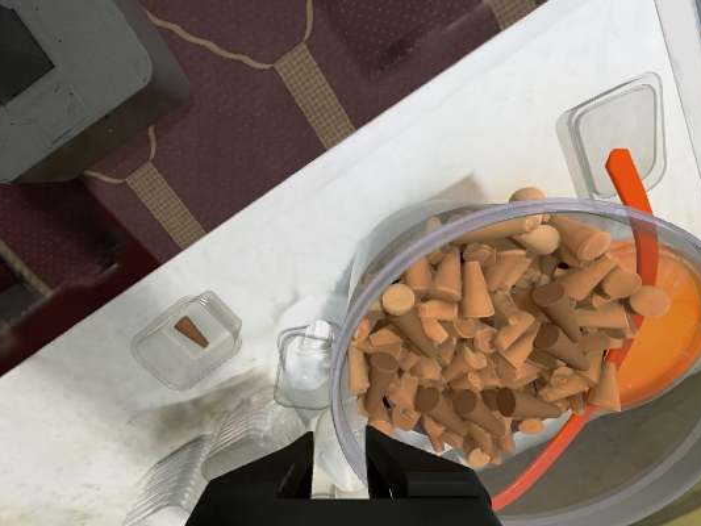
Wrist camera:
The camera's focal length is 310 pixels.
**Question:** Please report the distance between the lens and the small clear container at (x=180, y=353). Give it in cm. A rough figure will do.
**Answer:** I'd say 34 cm.

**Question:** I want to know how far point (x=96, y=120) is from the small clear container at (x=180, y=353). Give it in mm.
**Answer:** 660 mm

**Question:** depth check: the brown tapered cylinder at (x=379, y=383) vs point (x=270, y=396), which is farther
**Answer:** That would be point (x=270, y=396).

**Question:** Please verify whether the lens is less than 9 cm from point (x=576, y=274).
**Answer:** No.

